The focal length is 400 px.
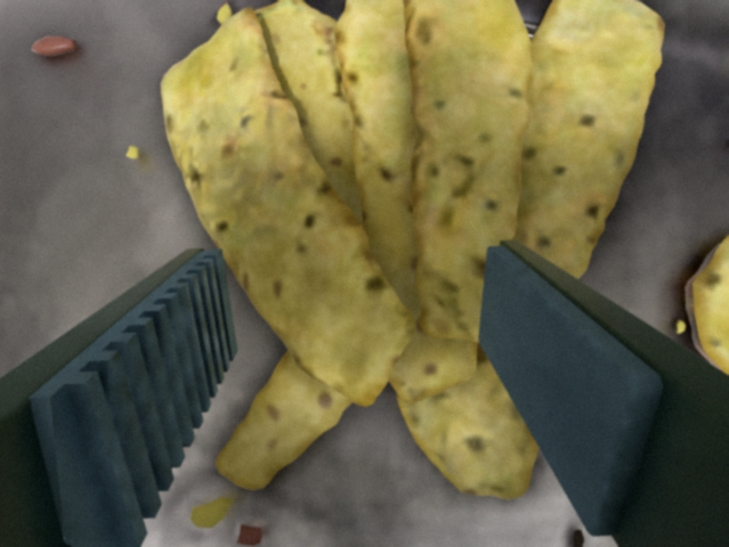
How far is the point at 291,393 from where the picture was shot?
0.15 metres

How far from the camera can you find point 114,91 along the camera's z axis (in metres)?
0.17

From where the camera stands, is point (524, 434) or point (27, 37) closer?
point (524, 434)

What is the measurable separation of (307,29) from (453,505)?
0.643ft

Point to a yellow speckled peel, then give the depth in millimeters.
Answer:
(351,333), 131 millimeters

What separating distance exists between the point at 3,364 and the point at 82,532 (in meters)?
0.17

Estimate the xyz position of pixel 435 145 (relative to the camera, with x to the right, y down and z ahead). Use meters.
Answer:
(0.024, -0.044, 0.136)

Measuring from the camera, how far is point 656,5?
0.16m

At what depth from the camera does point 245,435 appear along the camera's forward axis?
0.475ft

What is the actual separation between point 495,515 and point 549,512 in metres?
0.02

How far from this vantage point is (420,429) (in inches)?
5.83

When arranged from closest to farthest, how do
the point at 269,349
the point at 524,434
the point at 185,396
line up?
the point at 185,396 → the point at 524,434 → the point at 269,349

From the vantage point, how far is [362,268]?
0.13 metres

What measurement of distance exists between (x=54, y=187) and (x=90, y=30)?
0.237 ft

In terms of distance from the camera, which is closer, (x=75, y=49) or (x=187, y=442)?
(x=187, y=442)

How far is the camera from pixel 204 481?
0.15 m

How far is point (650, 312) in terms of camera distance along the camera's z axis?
0.15 m

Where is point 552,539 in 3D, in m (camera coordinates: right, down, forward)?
(0.069, 0.098, 0.145)
